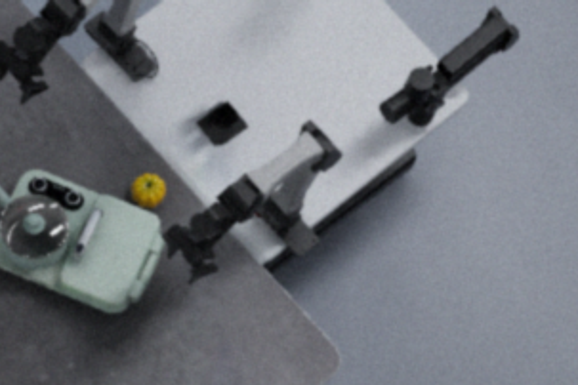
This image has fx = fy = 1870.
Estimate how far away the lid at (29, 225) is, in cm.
426.2
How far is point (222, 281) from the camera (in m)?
4.538
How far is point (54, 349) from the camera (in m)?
4.409
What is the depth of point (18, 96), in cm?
459.1
